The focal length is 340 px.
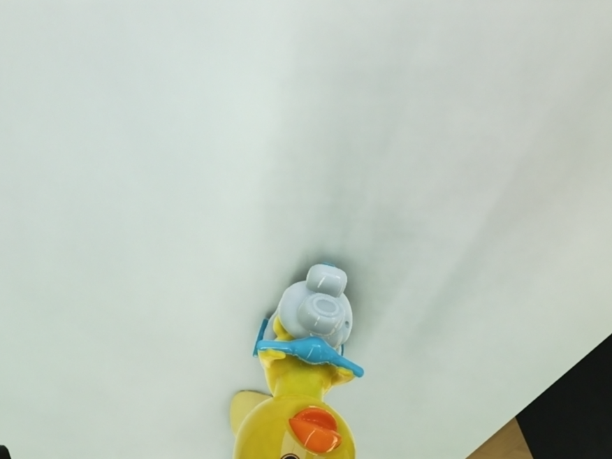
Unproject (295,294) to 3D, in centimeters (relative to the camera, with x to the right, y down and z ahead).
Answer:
(-0.6, 3.6, 18.5)

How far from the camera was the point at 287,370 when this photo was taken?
17.5cm

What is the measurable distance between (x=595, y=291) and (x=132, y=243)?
270mm

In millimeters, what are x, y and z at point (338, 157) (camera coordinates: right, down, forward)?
(16, -35, 165)

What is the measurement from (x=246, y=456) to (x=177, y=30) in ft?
0.587

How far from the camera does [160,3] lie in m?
0.139

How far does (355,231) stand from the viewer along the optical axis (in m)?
0.186

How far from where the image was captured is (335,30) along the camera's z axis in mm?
138

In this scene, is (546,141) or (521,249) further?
(521,249)

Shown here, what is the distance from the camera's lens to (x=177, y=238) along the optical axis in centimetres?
20.1

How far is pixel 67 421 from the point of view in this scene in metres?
0.336

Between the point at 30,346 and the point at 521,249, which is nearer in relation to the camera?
the point at 521,249

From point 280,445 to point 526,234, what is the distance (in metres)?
0.155

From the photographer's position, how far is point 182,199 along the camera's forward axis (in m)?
0.187

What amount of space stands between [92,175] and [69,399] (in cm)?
25.5

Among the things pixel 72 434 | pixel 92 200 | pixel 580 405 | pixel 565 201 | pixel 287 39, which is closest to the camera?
pixel 287 39

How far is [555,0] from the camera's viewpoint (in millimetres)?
127
